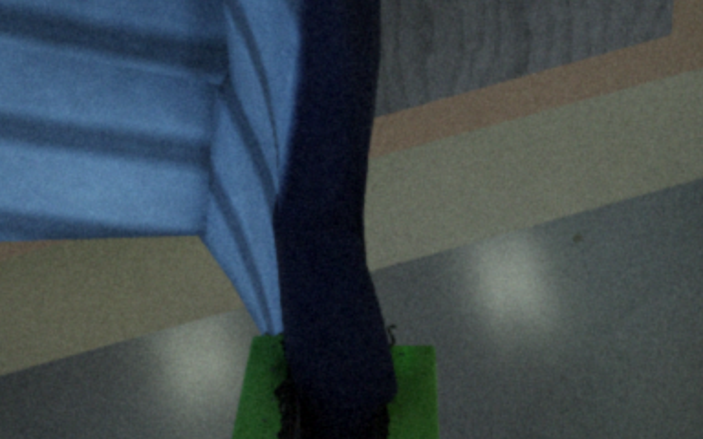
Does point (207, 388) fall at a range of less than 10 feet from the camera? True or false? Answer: true
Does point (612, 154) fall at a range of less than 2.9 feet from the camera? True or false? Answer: false
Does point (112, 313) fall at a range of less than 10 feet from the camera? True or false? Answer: true
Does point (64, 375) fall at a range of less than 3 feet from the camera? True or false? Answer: false
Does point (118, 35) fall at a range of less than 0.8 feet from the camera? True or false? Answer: true
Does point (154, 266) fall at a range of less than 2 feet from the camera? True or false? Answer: false
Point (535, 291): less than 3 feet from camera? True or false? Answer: false
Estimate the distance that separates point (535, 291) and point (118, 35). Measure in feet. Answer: 5.9 feet
